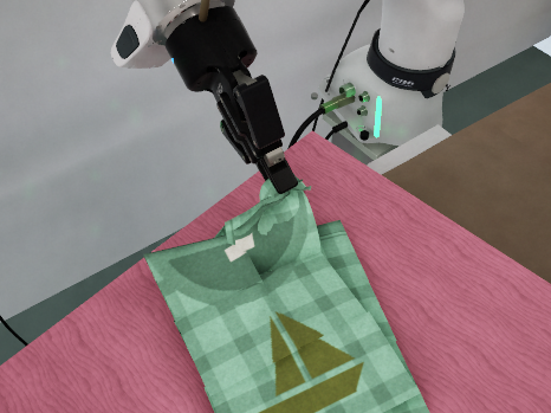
the point at (7, 342) z distance from camera:
139.5 centimeters
the point at (470, 110) distance to camera:
192.4 centimeters
nearer of the point at (32, 339) and the point at (239, 362):
the point at (239, 362)
